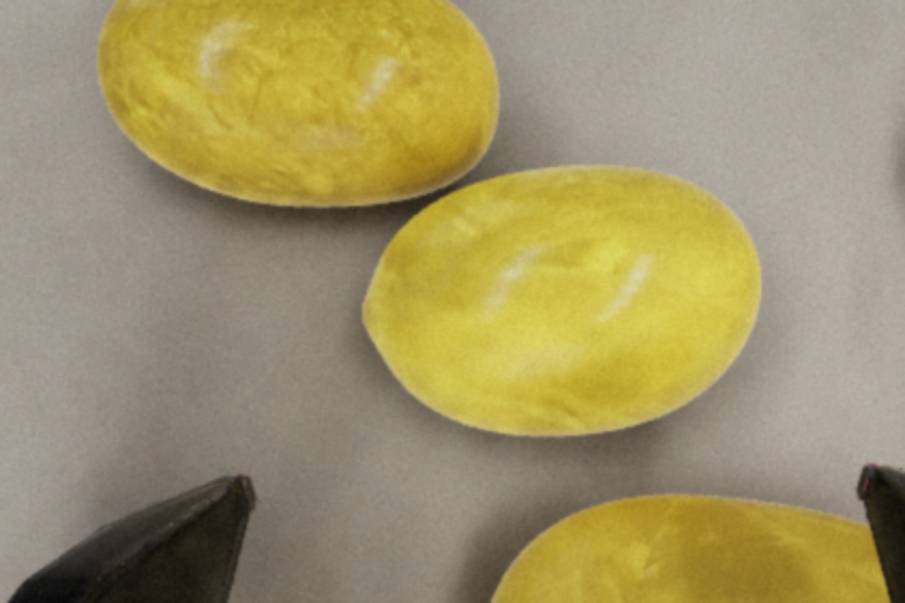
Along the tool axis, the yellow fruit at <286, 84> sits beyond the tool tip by 6.1 cm.
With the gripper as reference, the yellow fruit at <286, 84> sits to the left.
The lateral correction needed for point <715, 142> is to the right.
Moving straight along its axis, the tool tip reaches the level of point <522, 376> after 2.5 cm.
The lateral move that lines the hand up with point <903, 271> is 8.8 cm to the right.
